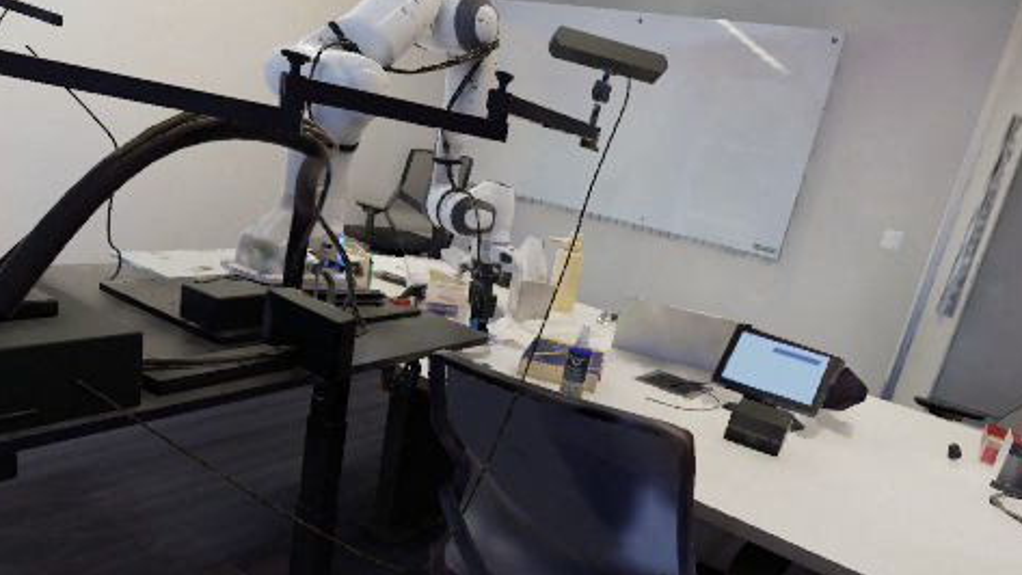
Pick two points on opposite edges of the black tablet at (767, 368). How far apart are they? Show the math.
True span ≈ 25.8 cm
Opposite edges: (724, 354), (829, 390)
Apparent span = √((829 - 724)² + (390 - 354)²) = 111 px
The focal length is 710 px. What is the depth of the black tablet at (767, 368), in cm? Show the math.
Distance = focal length · true span / apparent span = 710 · 25.8 / 111 = 165.0 cm
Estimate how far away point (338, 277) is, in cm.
129.3
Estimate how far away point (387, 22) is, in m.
1.25
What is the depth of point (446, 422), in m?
1.23
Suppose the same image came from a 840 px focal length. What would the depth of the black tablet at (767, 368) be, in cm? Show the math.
Distance = focal length · true span / apparent span = 840 · 25.8 / 111 = 195.2 cm
